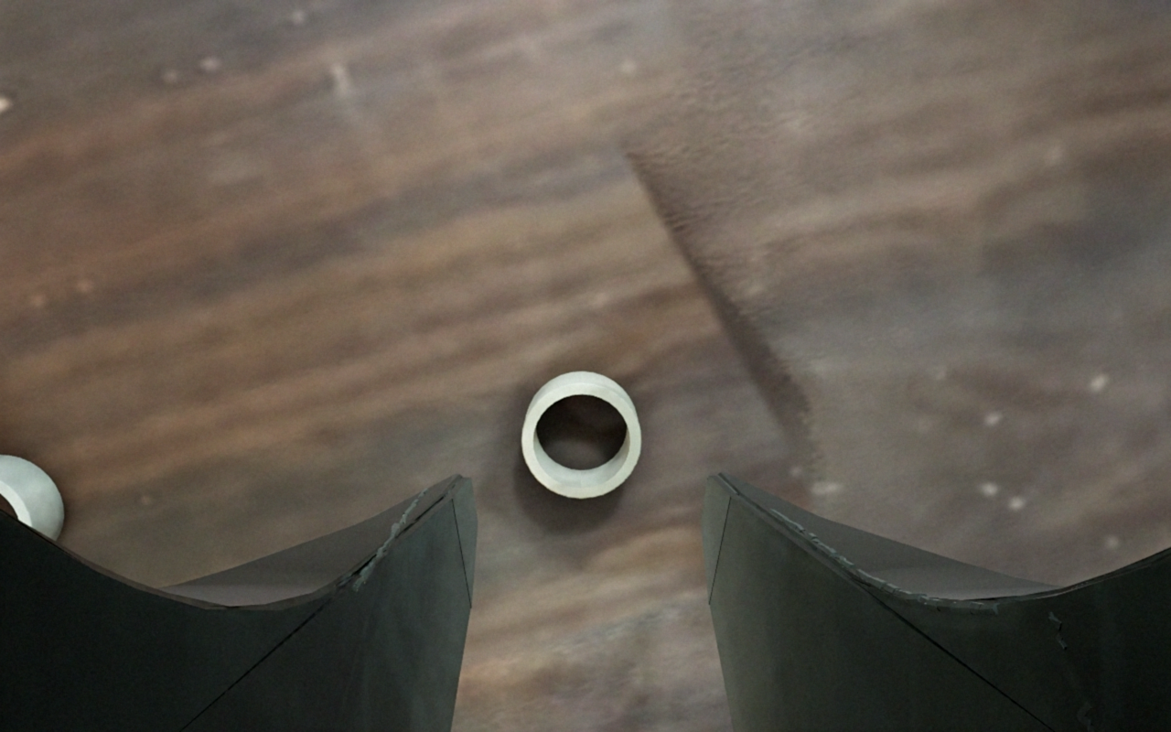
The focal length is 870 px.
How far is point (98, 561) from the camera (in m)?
0.170
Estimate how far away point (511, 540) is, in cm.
16.9
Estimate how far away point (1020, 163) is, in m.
0.156
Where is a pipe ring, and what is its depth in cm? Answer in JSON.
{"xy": [595, 480], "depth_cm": 15.8}
